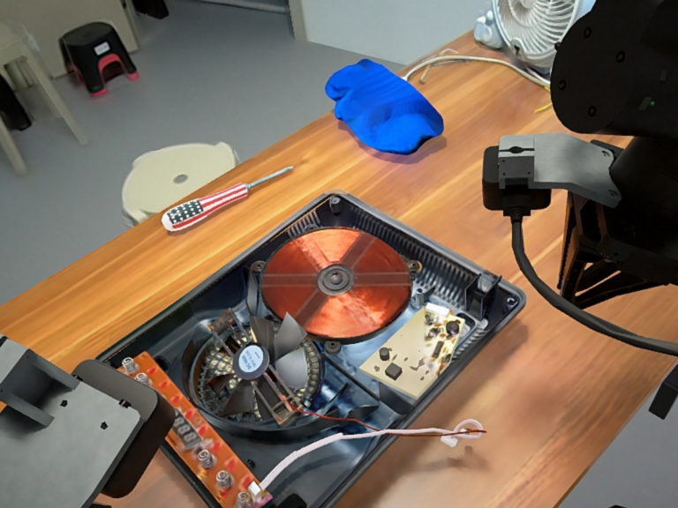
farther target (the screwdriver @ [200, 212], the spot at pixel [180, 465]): the screwdriver @ [200, 212]
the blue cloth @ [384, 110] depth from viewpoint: 34in
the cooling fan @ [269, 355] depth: 22in
